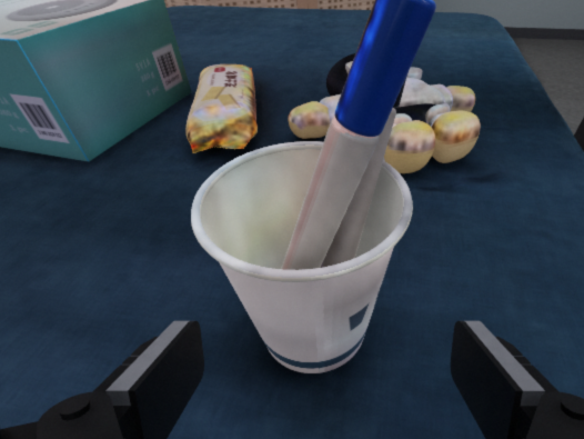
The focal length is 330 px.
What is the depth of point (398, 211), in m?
0.122
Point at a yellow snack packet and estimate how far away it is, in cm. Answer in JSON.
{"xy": [219, 97], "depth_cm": 31.4}
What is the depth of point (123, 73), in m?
0.309
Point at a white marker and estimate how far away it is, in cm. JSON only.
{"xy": [318, 209], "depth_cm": 11.0}
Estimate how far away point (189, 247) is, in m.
0.219
